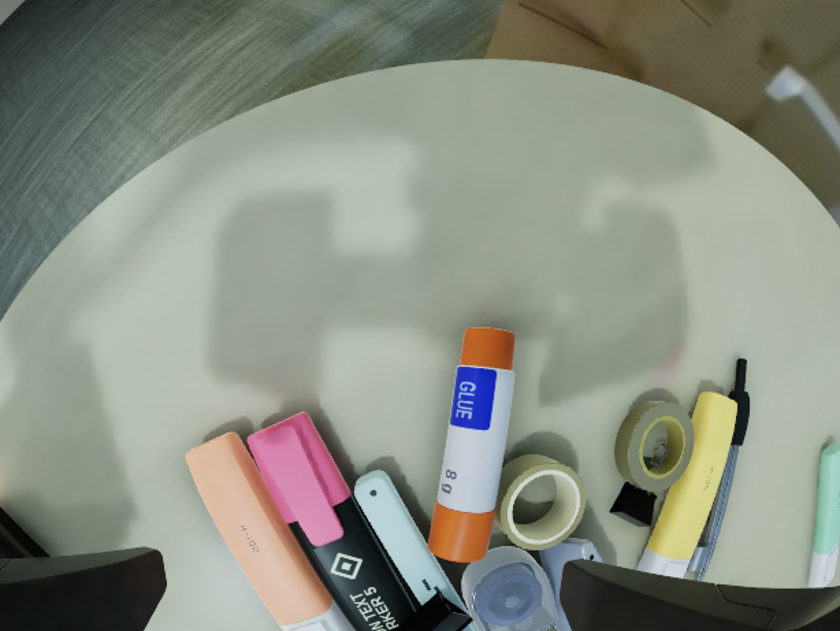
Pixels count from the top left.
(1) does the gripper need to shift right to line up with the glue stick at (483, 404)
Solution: Yes.
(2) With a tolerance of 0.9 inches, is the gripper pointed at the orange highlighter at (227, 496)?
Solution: No.
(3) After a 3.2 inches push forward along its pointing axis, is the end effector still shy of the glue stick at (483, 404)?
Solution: No.
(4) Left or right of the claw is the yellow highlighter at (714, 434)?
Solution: right
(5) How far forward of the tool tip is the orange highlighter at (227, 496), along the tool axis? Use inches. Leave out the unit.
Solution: 2
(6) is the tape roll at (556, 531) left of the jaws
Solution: No.
